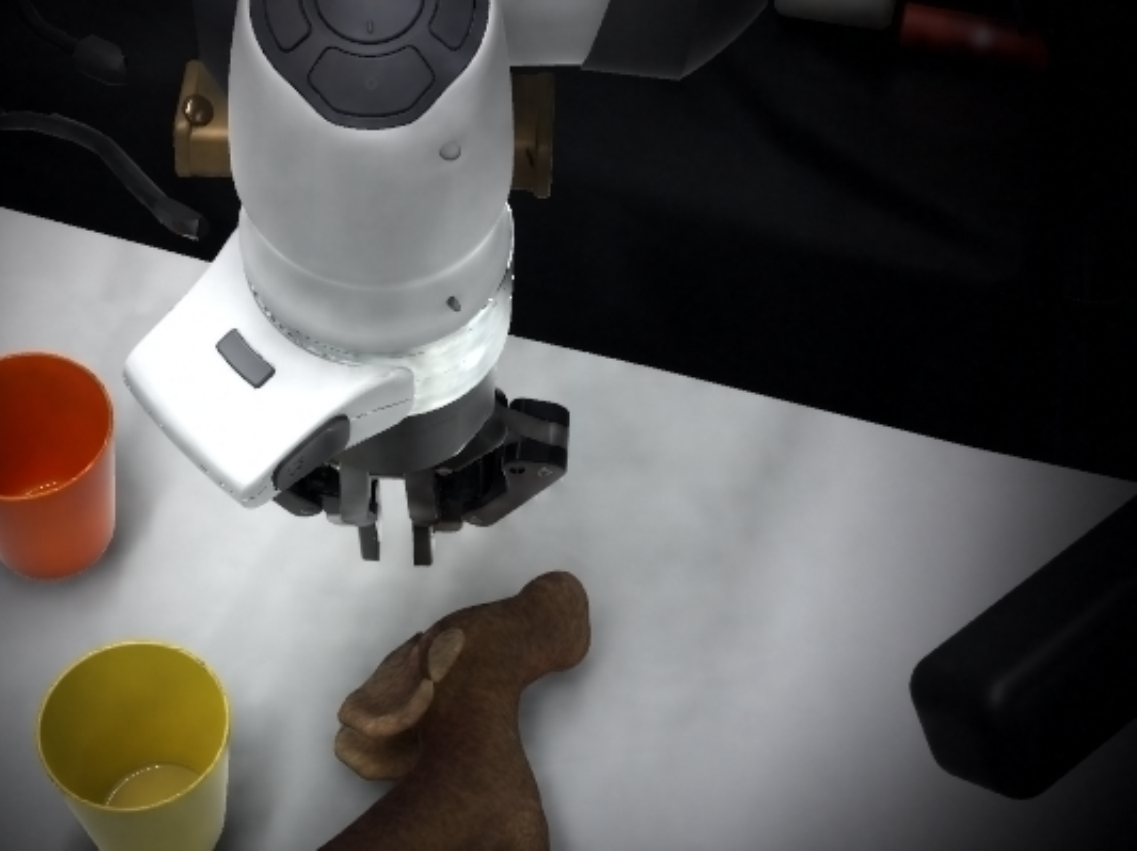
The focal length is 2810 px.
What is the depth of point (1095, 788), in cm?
117.0
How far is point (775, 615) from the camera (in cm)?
122.4
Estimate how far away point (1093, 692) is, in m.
0.577
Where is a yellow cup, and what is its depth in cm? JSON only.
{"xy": [120, 745], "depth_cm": 117.4}
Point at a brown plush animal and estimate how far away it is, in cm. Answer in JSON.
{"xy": [429, 724], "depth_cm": 115.1}
